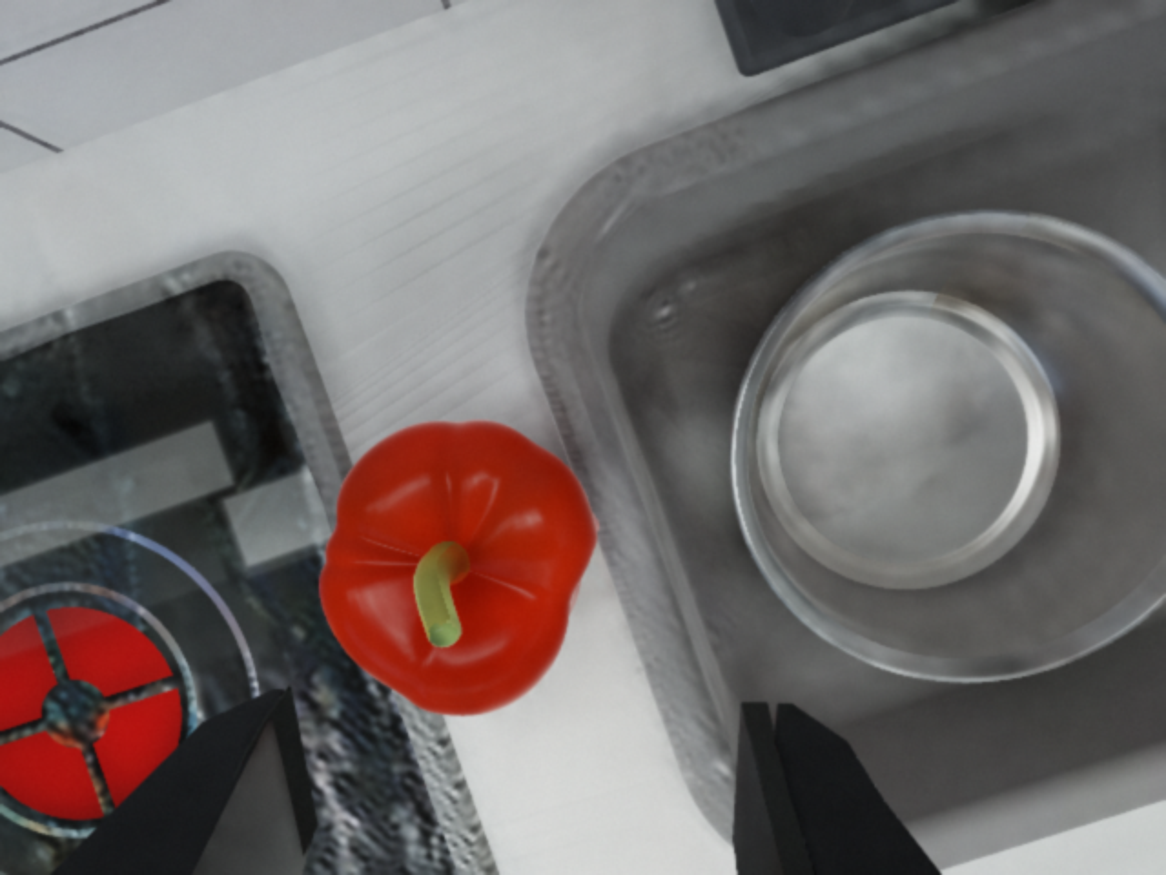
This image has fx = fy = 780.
To fit around the red capsicum seen at (438,529), the fingers should spread 0.043 meters.
From where the picture was taken, the red capsicum seen at (438,529) is about 0.131 meters away.
